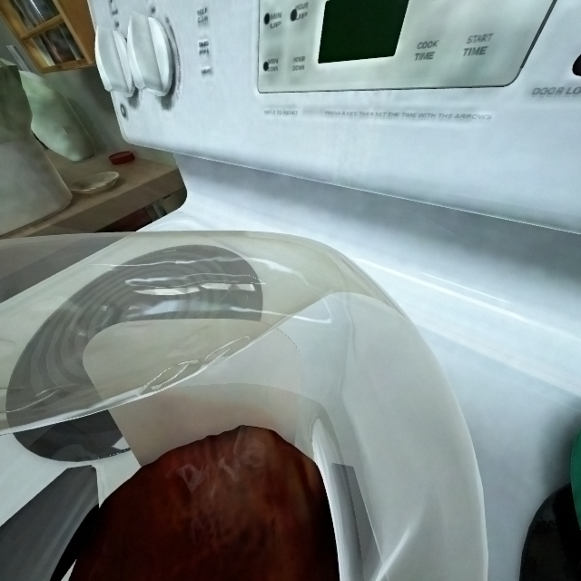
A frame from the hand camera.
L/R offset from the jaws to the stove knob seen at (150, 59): 4 inches to the left
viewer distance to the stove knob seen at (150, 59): 7 inches
